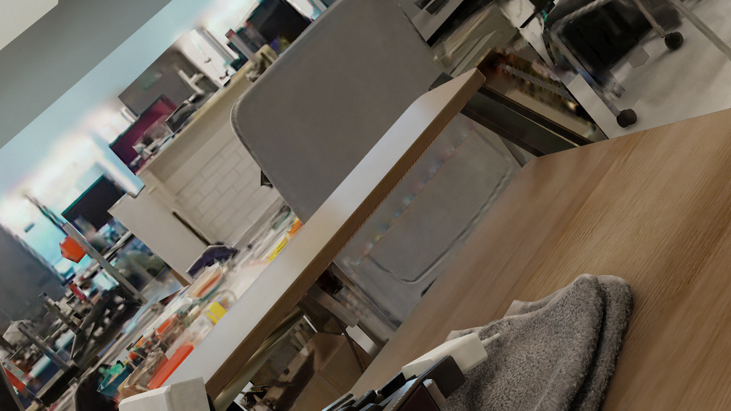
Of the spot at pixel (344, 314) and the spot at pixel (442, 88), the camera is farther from the spot at pixel (344, 314).
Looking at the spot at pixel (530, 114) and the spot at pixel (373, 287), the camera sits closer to the spot at pixel (530, 114).
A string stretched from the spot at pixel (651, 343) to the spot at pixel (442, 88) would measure 44.3 cm.
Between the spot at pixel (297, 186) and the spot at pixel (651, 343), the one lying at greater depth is the spot at pixel (297, 186).
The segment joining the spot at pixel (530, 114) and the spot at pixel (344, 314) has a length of 102.9 cm.
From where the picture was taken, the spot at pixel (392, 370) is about 70.7 cm away.
